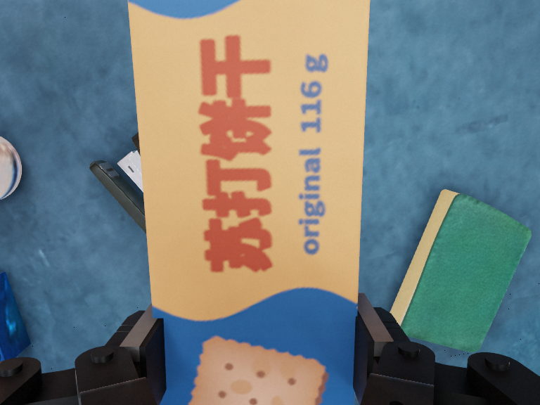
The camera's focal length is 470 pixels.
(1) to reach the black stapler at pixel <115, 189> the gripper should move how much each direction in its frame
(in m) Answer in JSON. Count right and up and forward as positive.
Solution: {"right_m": -0.106, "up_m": 0.014, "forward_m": 0.204}
